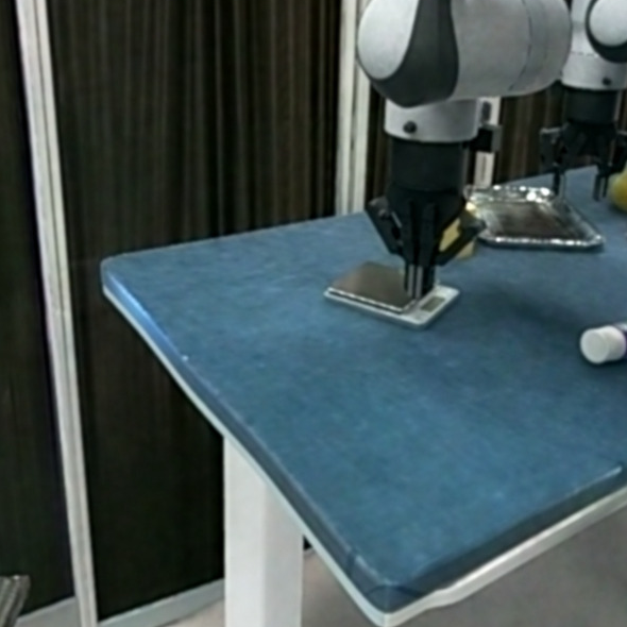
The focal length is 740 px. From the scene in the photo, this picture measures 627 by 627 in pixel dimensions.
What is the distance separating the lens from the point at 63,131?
0.92 meters

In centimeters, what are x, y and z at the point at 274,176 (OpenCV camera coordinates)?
(-6.1, -21.9, 113.4)

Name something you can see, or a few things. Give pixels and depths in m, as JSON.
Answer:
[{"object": "digital scale", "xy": [383, 298], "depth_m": 0.814}]

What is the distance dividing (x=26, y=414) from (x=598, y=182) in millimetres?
880

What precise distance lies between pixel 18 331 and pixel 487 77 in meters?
0.71

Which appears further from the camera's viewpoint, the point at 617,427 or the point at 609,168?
the point at 609,168

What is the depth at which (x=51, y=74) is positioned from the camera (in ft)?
2.87

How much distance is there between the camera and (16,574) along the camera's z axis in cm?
115.0

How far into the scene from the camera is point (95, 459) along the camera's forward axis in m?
1.15

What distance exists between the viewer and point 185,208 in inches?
41.98

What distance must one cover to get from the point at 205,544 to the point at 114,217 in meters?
0.64

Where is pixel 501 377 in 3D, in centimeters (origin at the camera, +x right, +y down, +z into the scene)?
(17.6, 5.5, 70.6)

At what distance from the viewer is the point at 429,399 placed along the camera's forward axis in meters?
0.67

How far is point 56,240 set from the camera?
0.96m

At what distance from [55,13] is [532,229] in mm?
718

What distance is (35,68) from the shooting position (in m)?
0.85
